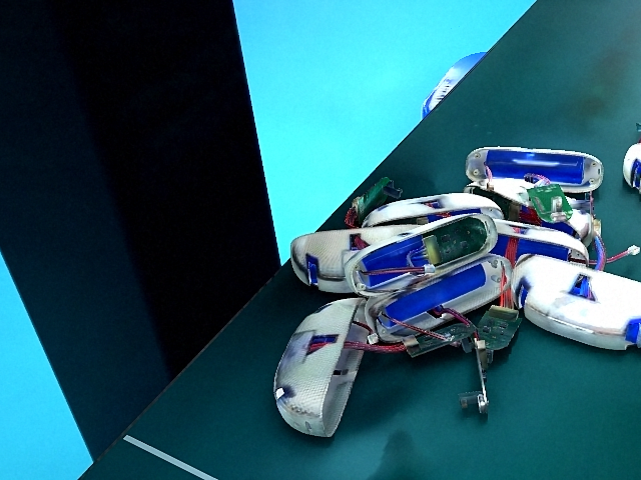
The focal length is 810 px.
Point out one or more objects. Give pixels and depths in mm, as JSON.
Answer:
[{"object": "heaped white shell", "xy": [407, 307], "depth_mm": 482}]

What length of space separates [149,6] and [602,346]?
0.330 m

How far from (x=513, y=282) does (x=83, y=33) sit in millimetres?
285

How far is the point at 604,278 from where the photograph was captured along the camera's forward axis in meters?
0.466

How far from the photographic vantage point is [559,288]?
0.470 metres

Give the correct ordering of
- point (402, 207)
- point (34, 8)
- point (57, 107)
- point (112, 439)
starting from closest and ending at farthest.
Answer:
point (34, 8), point (57, 107), point (402, 207), point (112, 439)

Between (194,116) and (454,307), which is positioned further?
(194,116)

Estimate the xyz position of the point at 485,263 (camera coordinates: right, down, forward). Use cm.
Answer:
(10.5, 1.5, 51.4)

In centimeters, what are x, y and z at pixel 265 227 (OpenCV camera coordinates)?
(-4.4, -1.0, 65.2)

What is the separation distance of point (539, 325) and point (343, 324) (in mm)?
118

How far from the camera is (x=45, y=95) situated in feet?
1.580

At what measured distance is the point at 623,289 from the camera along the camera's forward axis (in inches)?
18.04

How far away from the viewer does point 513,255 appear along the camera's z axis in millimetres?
506

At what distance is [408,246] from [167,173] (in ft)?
0.543

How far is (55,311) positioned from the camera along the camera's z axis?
63.2cm

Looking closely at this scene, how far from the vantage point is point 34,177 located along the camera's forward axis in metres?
0.538

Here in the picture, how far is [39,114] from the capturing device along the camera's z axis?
1.625 ft

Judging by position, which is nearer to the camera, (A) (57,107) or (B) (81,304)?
(A) (57,107)
